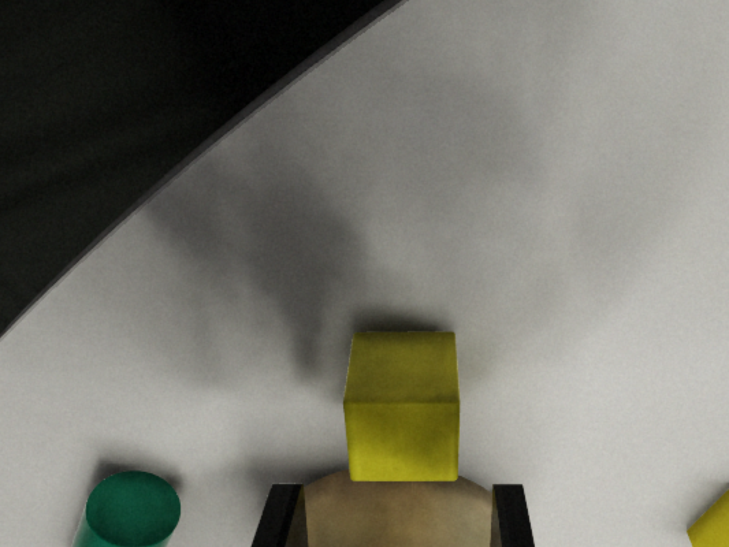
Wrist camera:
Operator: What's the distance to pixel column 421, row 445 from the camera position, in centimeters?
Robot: Relative to the camera, pixel column 421, row 445 sits at a depth of 17.4 cm.
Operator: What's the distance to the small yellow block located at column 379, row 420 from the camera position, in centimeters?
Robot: Relative to the camera, the small yellow block located at column 379, row 420 sits at a depth of 17.0 cm.
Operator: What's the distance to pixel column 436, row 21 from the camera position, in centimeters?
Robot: Relative to the camera, pixel column 436, row 21 sits at a depth of 14.6 cm.
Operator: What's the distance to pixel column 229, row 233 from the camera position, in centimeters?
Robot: Relative to the camera, pixel column 229, row 233 sits at a depth of 17.9 cm.
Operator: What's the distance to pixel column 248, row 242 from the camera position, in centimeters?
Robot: Relative to the camera, pixel column 248, row 242 sits at a depth of 18.0 cm.
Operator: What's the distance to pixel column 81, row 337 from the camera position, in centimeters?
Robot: Relative to the camera, pixel column 81, row 337 sits at a depth of 20.2 cm.
